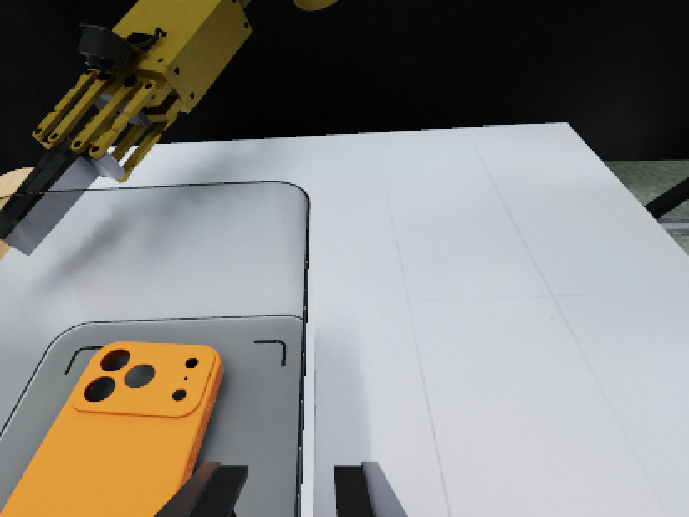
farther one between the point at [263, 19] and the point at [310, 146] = the point at [263, 19]
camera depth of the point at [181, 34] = 13.8 inches
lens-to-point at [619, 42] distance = 48.6 inches
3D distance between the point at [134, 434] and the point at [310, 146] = 13.0 inches
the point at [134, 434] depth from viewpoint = 9.5 inches
